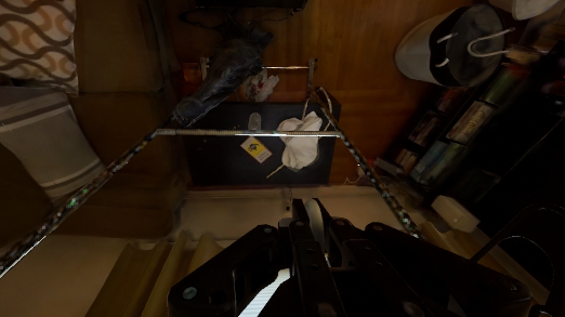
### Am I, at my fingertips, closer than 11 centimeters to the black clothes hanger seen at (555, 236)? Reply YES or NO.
NO.

